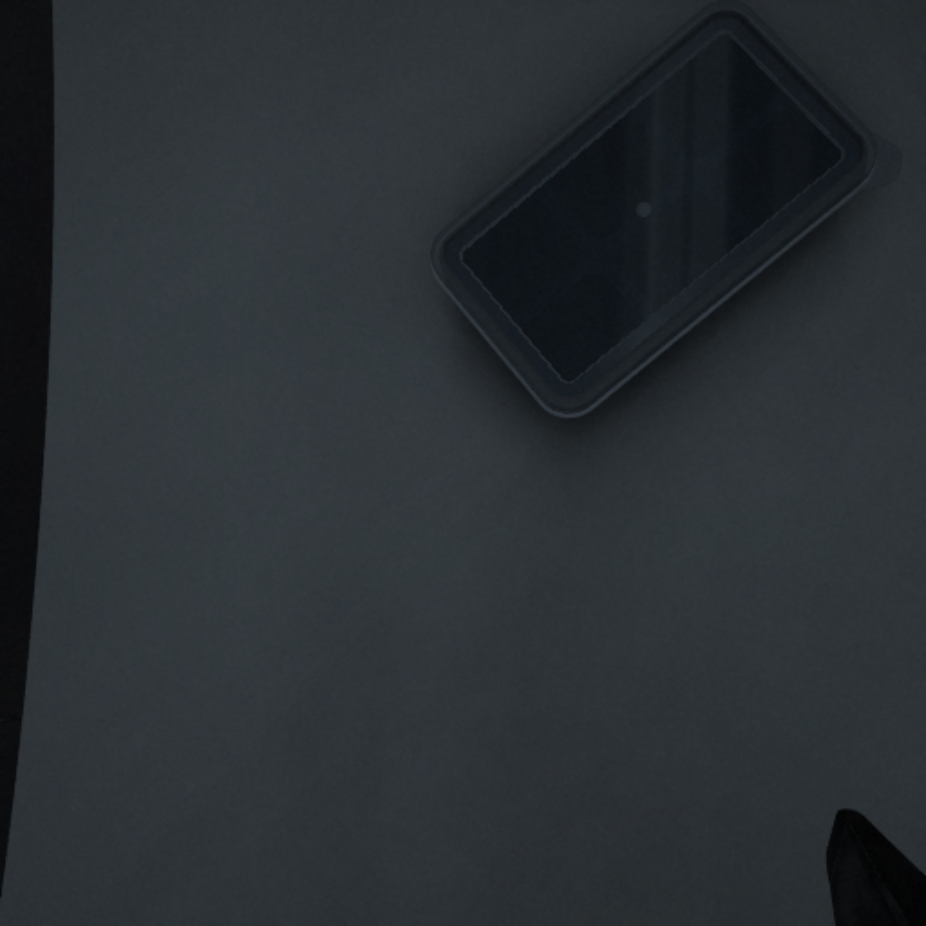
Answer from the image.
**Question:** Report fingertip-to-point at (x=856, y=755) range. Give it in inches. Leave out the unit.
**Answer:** 8.8

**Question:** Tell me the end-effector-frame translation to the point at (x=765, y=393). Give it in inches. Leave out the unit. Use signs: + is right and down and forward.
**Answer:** (3.5, 1.3, 8.1)

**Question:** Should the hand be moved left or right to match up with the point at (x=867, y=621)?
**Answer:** right

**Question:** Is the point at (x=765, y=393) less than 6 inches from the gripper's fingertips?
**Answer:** no

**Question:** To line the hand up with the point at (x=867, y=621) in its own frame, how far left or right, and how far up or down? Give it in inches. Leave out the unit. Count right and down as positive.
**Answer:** (4.6, 3.5)

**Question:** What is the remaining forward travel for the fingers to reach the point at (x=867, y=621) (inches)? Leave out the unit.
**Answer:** 6.6

